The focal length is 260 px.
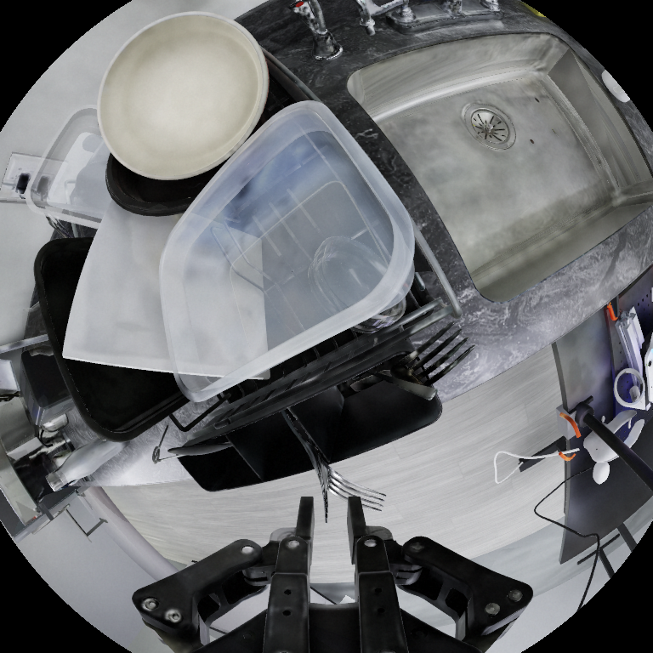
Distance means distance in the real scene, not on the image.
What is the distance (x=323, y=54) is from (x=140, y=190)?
32.1 centimetres

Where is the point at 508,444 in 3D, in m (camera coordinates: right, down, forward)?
(1.041, 0.672, 1.135)

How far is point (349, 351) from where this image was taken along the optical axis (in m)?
0.217

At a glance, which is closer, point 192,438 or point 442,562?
point 442,562

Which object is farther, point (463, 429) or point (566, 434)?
point (463, 429)

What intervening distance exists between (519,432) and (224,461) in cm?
153.6

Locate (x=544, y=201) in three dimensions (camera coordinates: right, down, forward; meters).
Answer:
(0.421, -0.242, 0.339)

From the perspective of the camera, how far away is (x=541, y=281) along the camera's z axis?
10.08 inches

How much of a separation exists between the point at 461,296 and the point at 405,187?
147 mm

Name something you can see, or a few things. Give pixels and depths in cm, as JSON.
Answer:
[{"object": "clear rectangular container", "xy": [358, 246], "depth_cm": 16.0}, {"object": "cream bowl", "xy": [181, 77], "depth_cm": 14.1}, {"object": "fork", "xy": [316, 466], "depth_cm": 17.3}, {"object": "metal utensil", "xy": [428, 395], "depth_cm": 12.4}, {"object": "black dish rack", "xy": [420, 298], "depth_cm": 27.9}]

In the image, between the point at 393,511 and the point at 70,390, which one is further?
the point at 393,511

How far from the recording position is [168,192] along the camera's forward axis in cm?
19.9

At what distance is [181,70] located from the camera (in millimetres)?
133

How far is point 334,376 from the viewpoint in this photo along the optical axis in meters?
0.184

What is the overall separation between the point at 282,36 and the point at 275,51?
0.031m

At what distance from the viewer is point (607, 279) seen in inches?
8.74

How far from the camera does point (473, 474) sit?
47.76 inches

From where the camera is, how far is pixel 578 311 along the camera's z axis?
0.807ft
